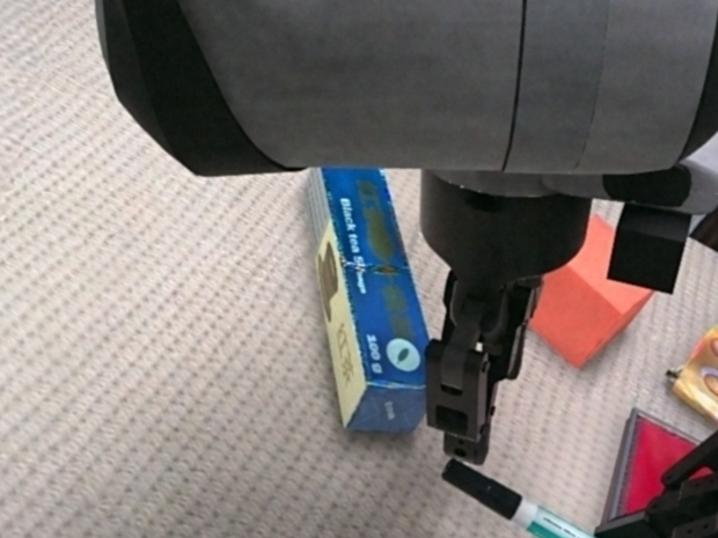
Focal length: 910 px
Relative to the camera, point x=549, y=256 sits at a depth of 0.378 m.
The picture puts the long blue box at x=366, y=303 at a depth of 0.576 m.
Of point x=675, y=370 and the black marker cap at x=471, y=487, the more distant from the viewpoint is point x=675, y=370.
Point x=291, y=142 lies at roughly 0.237 m from the camera.
